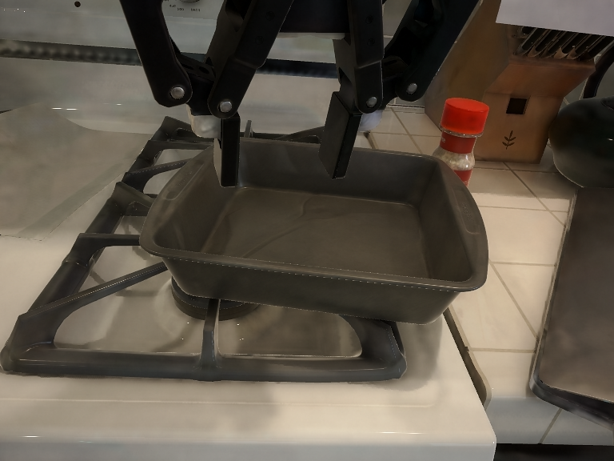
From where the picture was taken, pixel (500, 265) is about 0.439 m away.
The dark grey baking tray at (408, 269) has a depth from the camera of 0.371 m.
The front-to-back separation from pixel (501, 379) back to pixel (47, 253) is 0.098 m.
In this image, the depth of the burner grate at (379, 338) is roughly 0.317 m.
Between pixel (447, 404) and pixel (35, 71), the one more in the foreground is pixel (447, 404).
